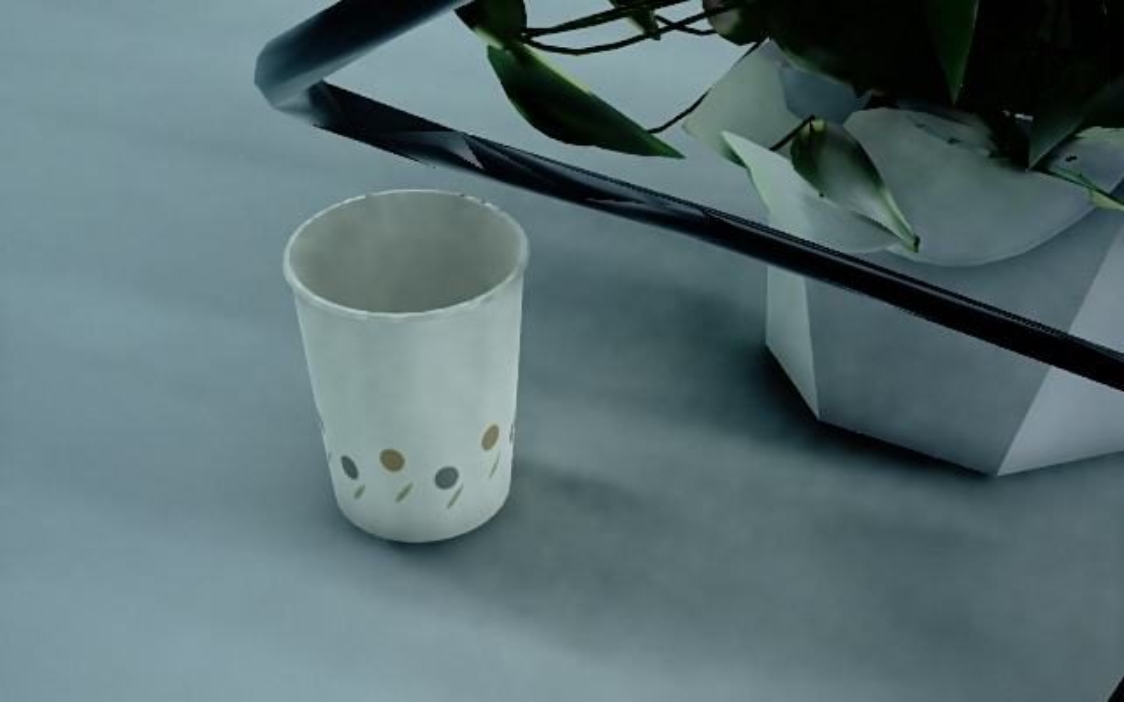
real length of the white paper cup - 0.103 m.
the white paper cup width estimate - 0.059 m.
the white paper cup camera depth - 0.462 m.
